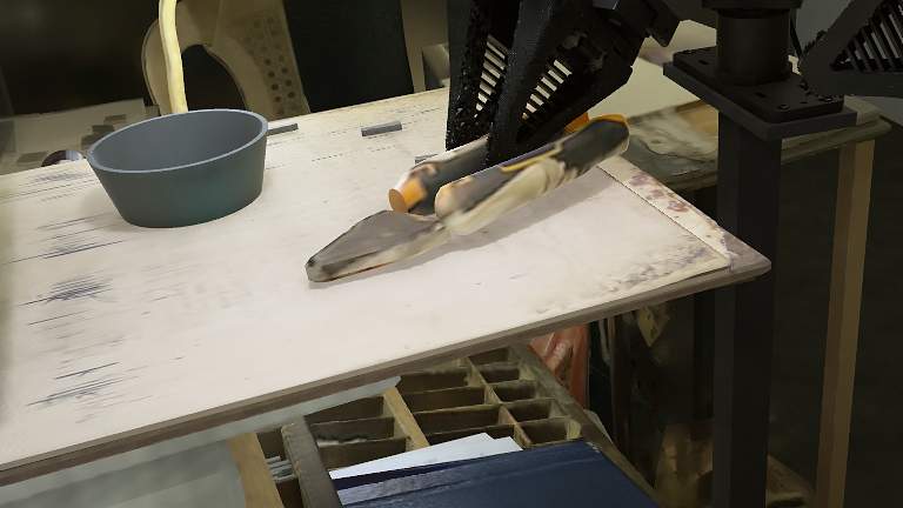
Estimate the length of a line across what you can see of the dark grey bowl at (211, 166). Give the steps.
Actual size ≈ 8.0 cm
Opposite edges: (102, 185), (265, 153)
Size in the image = √((265 - 102)² + (185 - 153)²) = 166 px
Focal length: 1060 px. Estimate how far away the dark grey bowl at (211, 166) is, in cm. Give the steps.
Depth = focal length · actual size / size in the image = 1060 · 8.0 / 166 = 51.1 cm
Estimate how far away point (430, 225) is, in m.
0.454
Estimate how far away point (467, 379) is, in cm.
103.8
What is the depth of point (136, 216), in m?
0.517
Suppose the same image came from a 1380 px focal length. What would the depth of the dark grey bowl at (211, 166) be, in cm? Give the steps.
Depth = focal length · actual size / size in the image = 1380 · 8.0 / 166 = 66.5 cm
